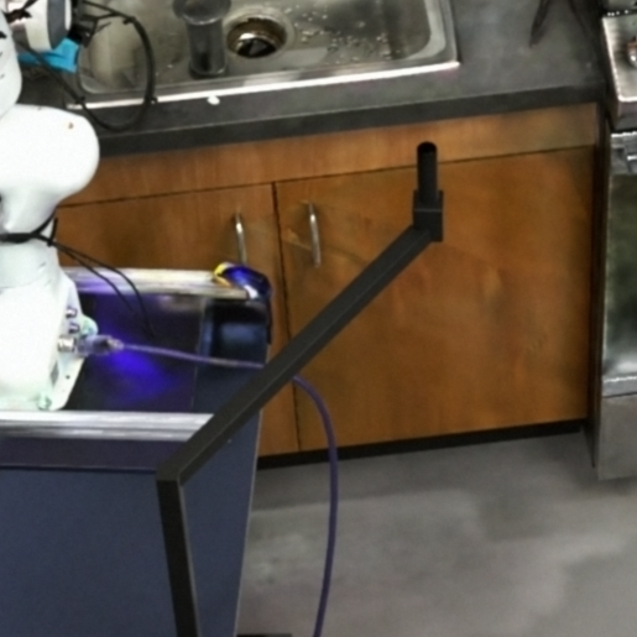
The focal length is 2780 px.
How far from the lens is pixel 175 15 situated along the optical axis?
412.7 cm

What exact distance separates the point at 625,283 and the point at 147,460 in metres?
0.880

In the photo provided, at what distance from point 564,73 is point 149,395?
74.8 centimetres

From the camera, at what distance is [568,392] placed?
169.62 inches

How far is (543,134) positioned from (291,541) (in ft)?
2.814

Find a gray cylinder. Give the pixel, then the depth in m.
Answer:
(199, 6), 3.983 m

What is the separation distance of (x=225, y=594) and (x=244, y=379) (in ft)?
1.139

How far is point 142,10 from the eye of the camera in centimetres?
413.5

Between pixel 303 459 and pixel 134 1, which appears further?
pixel 303 459

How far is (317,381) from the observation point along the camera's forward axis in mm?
4226

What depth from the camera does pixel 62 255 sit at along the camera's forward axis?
3.968 m

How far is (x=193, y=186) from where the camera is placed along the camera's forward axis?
153.45 inches

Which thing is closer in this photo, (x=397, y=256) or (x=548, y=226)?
(x=397, y=256)

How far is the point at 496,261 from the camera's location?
4.075 metres

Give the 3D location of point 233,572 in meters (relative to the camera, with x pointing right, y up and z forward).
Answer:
(-0.104, -0.308, 3.375)

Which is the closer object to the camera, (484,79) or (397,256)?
(397,256)

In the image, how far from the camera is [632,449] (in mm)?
4305

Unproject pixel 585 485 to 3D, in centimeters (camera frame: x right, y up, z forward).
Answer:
(42.6, -26.6, 442.5)
